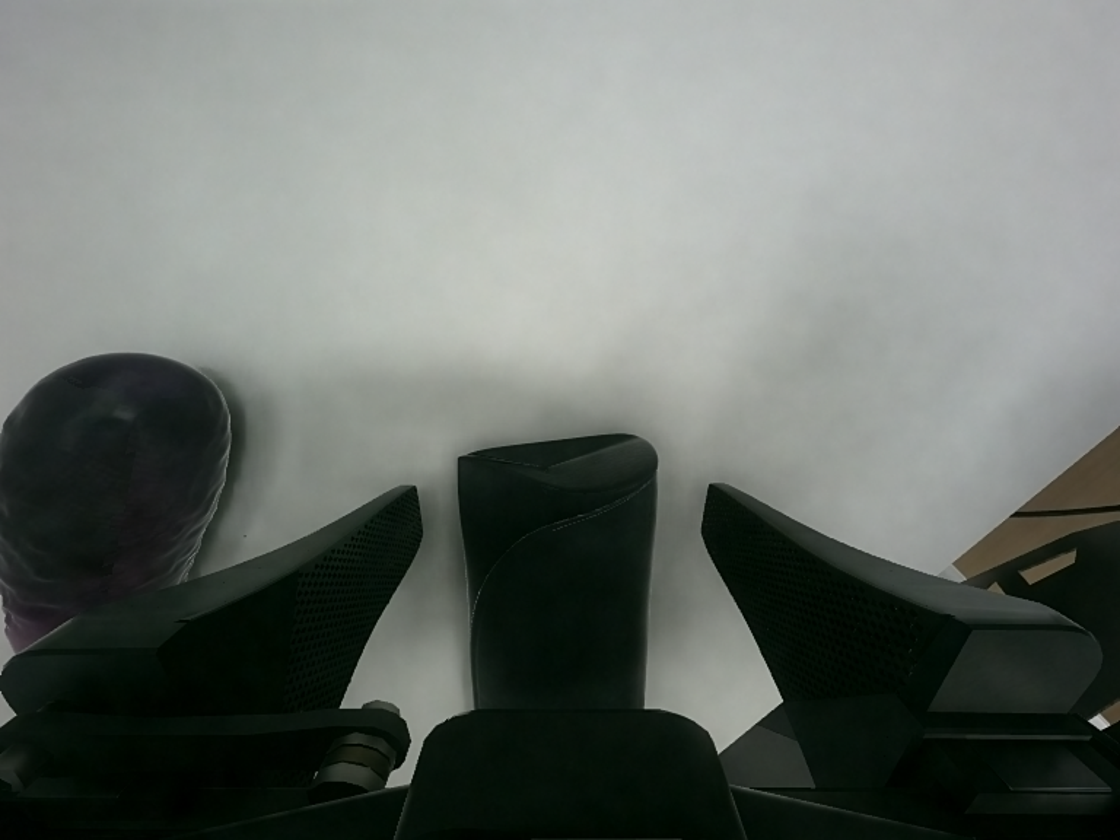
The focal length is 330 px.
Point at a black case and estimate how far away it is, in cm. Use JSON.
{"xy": [525, 578], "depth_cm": 10.4}
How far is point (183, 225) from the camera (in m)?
0.118
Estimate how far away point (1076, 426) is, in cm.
13.1
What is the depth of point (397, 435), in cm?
13.1
